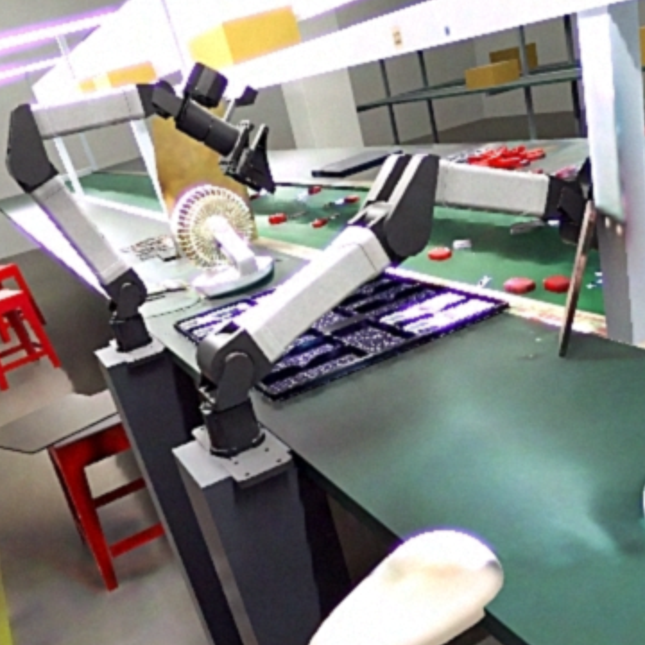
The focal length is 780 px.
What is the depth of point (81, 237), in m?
1.371
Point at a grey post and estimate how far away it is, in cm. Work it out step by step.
Location: (636, 291)
Endpoints: (607, 5), (631, 343)
Apparent size = sqrt((631 - 607)^2 + (343 - 5)^2) = 339 px
Actual size ≈ 38.0 cm
Distance = focal length * actual size / apparent size = 780 * 38.0 / 339 = 87.4 cm
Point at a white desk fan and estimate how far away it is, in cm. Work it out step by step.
Location: (206, 221)
Endpoints: (193, 188), (242, 293)
Apparent size = sqrt((242 - 193)^2 + (293 - 188)^2) = 116 px
Actual size ≈ 24.4 cm
Distance = focal length * actual size / apparent size = 780 * 24.4 / 116 = 164.1 cm
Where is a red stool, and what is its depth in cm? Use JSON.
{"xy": [92, 445], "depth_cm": 208.1}
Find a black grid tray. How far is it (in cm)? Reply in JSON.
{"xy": [352, 335], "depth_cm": 124.7}
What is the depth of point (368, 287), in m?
1.492
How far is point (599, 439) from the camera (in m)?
0.783
